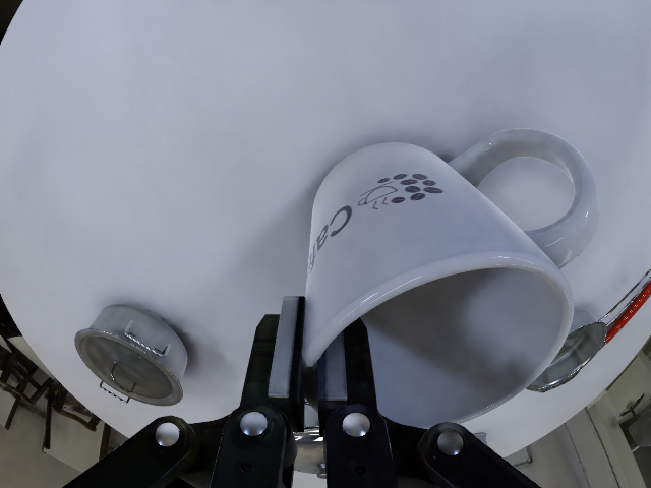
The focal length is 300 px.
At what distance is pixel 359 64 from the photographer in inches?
4.76

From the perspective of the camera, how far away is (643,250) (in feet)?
0.568

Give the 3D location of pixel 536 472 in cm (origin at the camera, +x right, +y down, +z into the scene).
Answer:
(105.1, 113.8, 94.3)

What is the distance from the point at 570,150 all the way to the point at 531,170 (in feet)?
0.263

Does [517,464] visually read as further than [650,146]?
Yes

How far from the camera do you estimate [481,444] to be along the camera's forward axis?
0.148 ft

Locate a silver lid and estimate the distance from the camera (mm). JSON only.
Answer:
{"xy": [134, 371], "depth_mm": 186}

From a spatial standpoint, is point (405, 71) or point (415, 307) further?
point (415, 307)

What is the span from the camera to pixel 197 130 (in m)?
0.137

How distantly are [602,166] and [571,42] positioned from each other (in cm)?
8.6

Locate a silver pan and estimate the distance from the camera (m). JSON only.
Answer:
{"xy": [580, 349], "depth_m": 0.227}

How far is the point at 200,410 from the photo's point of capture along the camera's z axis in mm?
288

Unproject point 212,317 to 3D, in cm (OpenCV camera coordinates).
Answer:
(-8.2, 5.3, 20.5)

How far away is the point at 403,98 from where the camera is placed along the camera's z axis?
129 millimetres

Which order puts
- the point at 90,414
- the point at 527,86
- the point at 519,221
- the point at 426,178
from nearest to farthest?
1. the point at 426,178
2. the point at 527,86
3. the point at 519,221
4. the point at 90,414

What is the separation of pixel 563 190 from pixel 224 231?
21.1 centimetres

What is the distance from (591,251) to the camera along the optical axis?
0.570ft

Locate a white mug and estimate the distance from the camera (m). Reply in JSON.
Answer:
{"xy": [383, 262], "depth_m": 0.062}

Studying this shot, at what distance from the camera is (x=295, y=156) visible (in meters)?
0.145

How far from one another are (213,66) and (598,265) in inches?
12.05
